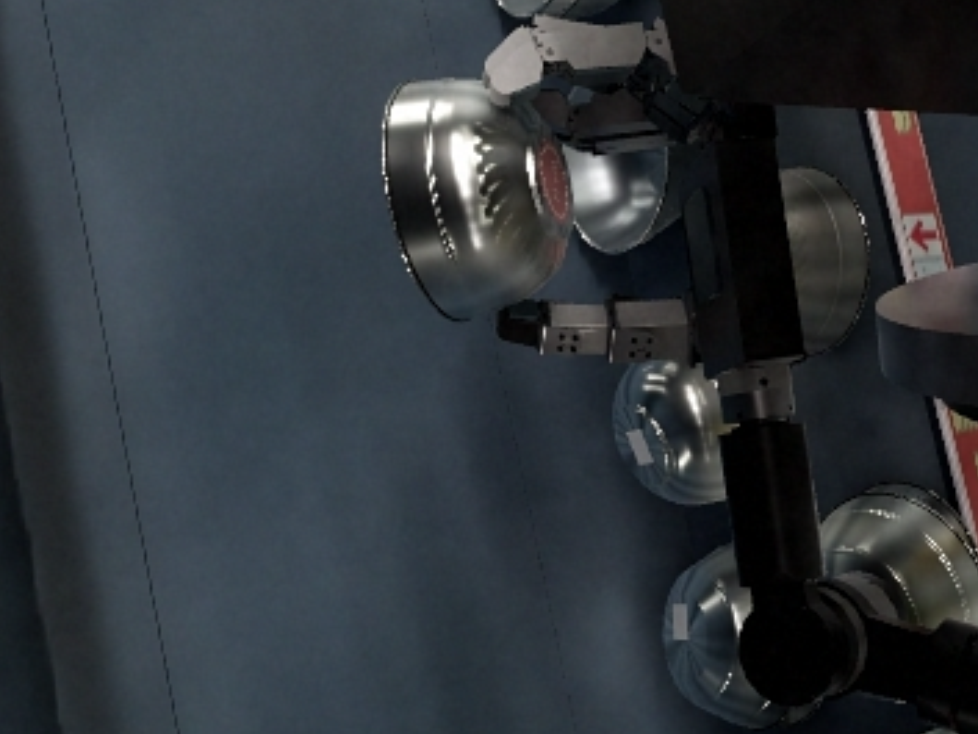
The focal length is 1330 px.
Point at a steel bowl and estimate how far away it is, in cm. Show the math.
Location: (475, 231)
Endpoints: (460, 80), (498, 309)
Size in pixels = √((498 - 460)² + (309 - 80)²) = 232 px
Real size ≈ 12.9 cm
Distance = focal length · real size / size in pixels = 1330 · 12.9 / 232 = 74.0 cm
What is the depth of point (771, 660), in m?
0.755
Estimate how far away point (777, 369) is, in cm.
74.4
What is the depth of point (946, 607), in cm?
88.3
